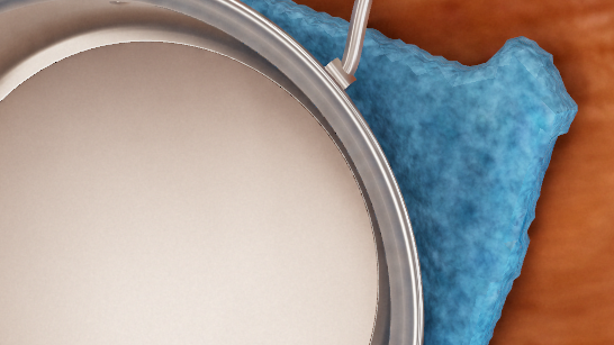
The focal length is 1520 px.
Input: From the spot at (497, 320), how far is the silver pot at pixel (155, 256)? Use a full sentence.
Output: The distance from the spot at (497, 320) to the silver pot at pixel (155, 256) is 5.7 cm.
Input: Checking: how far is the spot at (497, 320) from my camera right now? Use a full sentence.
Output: From the lens, the spot at (497, 320) is about 24.1 cm away.
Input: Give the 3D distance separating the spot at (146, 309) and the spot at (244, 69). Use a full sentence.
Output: The spot at (244, 69) lies at a distance from the spot at (146, 309) of about 4.3 cm.
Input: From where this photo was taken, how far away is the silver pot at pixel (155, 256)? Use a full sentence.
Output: The camera is separated from the silver pot at pixel (155, 256) by 25.1 cm.
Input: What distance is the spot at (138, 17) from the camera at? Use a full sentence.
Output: The camera's distance to the spot at (138, 17) comes out to 24.6 cm.
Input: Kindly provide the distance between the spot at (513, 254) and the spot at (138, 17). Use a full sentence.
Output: The 3D distance between the spot at (513, 254) and the spot at (138, 17) comes to 7.1 cm.
